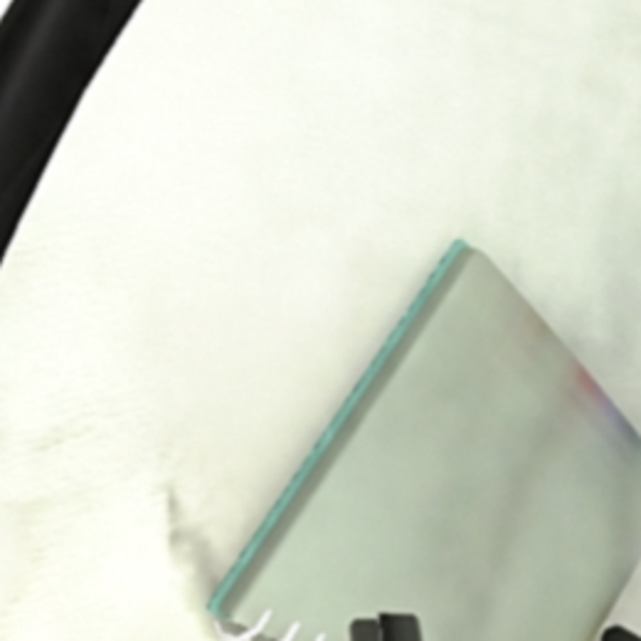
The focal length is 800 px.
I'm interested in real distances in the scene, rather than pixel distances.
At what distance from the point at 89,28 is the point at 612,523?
0.300m

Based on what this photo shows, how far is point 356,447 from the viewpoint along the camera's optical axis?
211 millimetres

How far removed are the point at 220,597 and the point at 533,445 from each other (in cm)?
11.5

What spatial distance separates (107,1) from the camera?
35 mm

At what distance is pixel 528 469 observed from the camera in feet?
0.835

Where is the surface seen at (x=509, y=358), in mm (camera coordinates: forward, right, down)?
(240, 58, 11)

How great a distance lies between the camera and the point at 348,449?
0.209 meters

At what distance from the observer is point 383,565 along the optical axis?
0.224m

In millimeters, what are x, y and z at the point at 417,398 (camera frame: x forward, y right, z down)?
(221, 27, 21)

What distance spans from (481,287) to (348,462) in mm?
64

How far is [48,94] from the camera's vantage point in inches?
1.36

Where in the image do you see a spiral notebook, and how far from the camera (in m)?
[452, 504], 0.236 m

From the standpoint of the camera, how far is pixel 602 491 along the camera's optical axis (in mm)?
283

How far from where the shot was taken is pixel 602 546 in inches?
11.43
